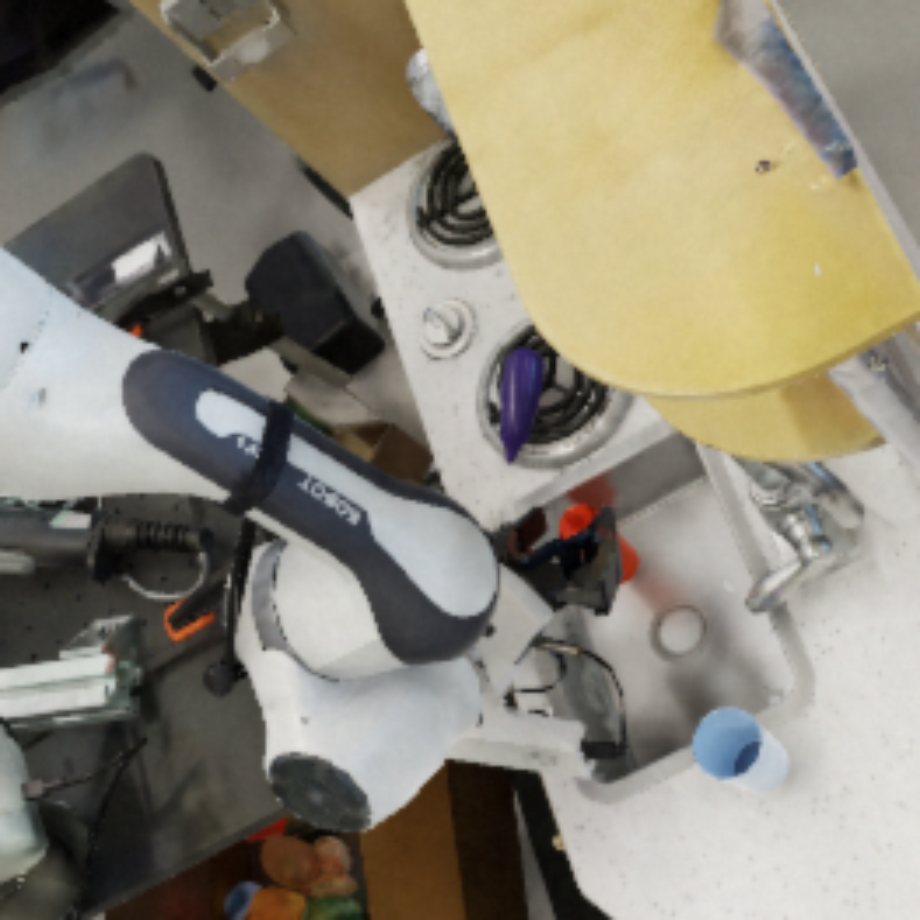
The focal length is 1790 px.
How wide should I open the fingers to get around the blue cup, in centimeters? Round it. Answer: 7cm.
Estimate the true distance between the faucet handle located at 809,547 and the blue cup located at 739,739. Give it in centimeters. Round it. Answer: 14cm.
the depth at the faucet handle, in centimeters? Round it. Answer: 118cm.
